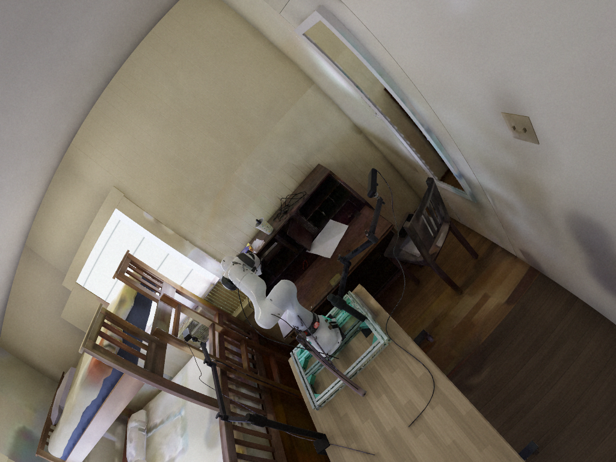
### Is the surface at (401, 98) farther from the camera than the surface at (437, 239), or is it the other way around?
The surface at (437, 239)

### Which is closer to the camera if you compare the chair at (418, 230) and the white paper sheet at (325, 243)?
The chair

### Tell me how far into the scene the small wooden cabinet door at (294, 228) sits, measured from the camera.
2.2 m

### what's the real distance the white paper sheet at (325, 243) to the chair at (418, 230)
0.7 m

### Check the photo: how much farther is the surface at (302, 253) than the surface at (357, 305)?
0.8 m

### Find the depth of the surface at (308, 98).
2.2 m

### Estimate how far from the lens the surface at (396, 338) is.
1.3 m

### distance camera the surface at (207, 45)
1.8 m

